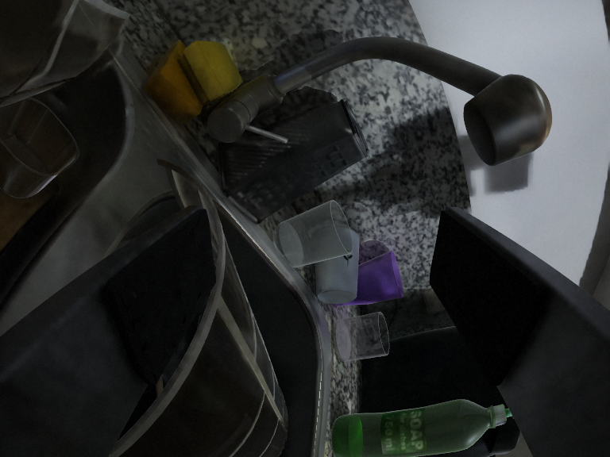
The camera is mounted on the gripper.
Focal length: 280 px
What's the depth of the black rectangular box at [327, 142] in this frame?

30.2 centimetres

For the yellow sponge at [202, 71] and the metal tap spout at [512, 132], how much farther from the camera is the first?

13.8 centimetres

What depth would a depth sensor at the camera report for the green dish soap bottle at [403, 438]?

31.4 centimetres

